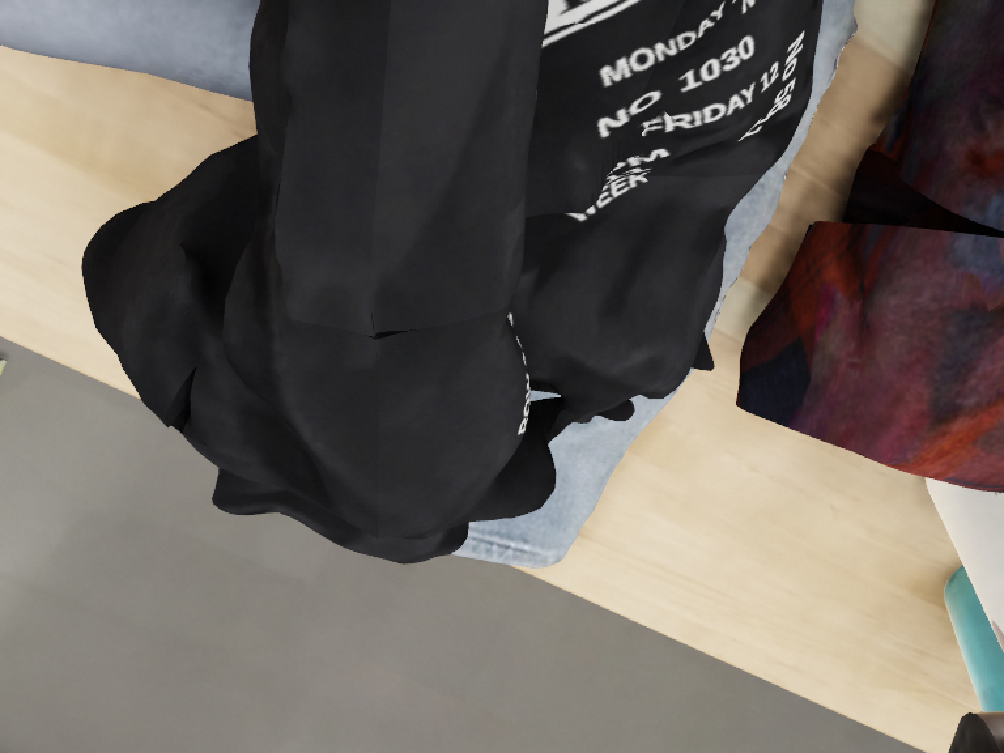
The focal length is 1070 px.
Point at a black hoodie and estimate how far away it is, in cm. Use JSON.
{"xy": [335, 251], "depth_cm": 21.8}
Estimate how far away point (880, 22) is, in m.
0.404
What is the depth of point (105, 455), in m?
1.788
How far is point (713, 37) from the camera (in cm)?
24.9
